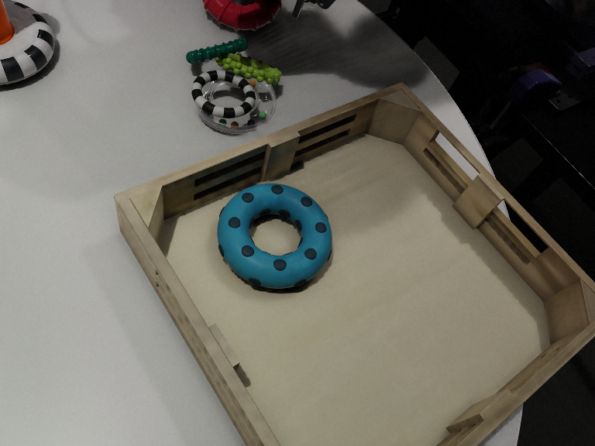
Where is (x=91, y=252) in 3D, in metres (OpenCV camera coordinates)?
(-0.163, 0.023, 0.401)

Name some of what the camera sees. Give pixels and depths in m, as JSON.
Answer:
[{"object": "blue ring", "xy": [249, 209], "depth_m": 0.418}, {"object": "striped ring", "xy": [197, 94], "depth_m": 0.465}, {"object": "light green ring", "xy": [245, 69], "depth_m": 0.487}, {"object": "dark green ring", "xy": [203, 53], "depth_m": 0.487}]

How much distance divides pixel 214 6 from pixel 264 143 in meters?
0.218

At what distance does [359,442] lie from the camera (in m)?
0.364

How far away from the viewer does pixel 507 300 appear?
454mm

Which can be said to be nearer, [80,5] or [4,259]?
[4,259]

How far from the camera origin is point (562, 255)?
427mm

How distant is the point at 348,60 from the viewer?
586 millimetres

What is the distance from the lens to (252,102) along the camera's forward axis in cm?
47.9

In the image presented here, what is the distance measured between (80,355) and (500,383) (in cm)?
32.4

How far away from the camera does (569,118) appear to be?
648 mm

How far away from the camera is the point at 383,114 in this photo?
0.501 metres

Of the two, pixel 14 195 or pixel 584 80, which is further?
pixel 584 80

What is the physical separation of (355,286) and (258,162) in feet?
0.448

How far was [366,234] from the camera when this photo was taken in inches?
18.11

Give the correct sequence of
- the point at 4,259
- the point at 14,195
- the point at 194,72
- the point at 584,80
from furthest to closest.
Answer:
the point at 584,80
the point at 194,72
the point at 14,195
the point at 4,259

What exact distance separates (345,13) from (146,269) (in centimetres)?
42.4

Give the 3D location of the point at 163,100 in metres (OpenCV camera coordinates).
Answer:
(-0.132, -0.121, 0.498)
